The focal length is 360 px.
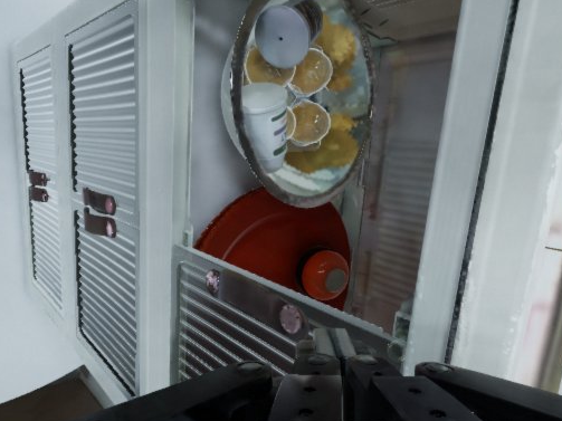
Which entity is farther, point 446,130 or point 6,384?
point 6,384

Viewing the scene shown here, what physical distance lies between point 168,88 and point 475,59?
0.721 ft

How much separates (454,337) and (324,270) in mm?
291

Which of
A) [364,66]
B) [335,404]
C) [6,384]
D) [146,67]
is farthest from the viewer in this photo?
[6,384]

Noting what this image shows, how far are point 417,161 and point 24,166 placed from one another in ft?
2.178

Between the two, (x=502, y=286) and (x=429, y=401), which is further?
(x=502, y=286)

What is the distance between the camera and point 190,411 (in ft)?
0.230

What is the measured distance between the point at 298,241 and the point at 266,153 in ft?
0.569

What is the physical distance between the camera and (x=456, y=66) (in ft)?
0.423

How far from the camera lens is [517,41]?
0.115m

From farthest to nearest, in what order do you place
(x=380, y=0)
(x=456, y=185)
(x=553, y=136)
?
(x=380, y=0)
(x=456, y=185)
(x=553, y=136)

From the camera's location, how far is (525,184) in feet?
0.374

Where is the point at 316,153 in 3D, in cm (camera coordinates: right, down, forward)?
(4.1, -6.4, 41.1)

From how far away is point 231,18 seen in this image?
0.345m

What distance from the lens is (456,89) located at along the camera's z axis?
0.424 ft

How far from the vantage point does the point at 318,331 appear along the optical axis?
5.21 inches

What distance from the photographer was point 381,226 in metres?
0.481

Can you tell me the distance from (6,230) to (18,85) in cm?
26.6

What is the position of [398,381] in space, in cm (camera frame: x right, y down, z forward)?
(2.4, 3.5, 7.1)

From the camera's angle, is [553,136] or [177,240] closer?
[553,136]

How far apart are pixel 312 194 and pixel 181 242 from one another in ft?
0.439

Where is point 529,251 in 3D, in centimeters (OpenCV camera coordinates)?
(8.1, 1.4, 11.4)

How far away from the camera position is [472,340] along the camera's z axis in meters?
0.127
